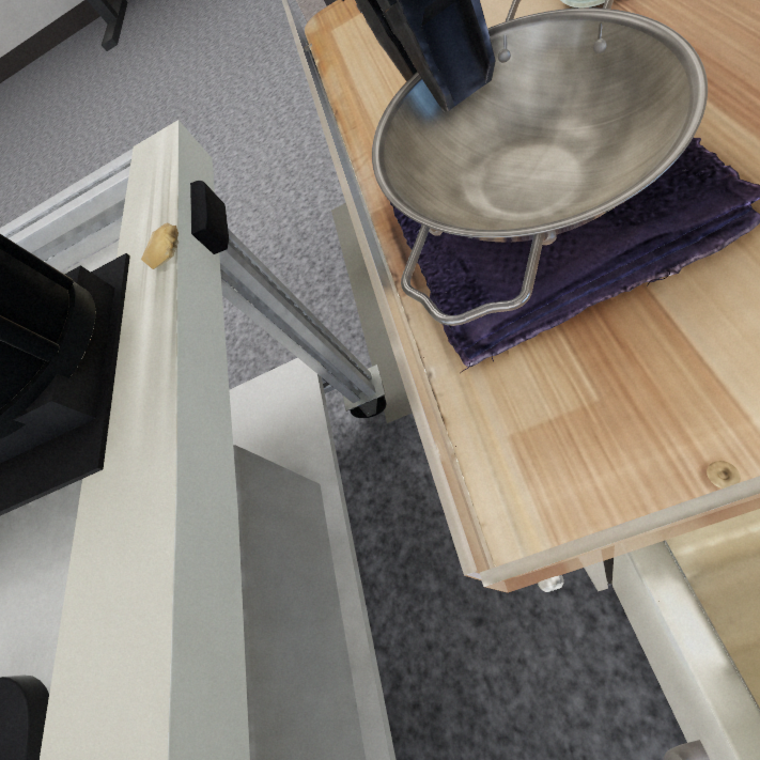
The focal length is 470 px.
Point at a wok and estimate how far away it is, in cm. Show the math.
Pixel: (630, 95)
Endpoints: (415, 239), (651, 18)
Size in the image = √((651 - 415)² + (239 - 18)²) = 323 px
Physical size ≈ 10.3 cm
Depth = focal length · physical size / size in the image = 470 · 10.3 / 323 = 15.0 cm
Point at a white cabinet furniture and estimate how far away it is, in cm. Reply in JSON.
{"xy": [741, 743], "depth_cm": 15.2}
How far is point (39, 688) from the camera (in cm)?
21.0
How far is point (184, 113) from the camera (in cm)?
168.0
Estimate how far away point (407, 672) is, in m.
0.58
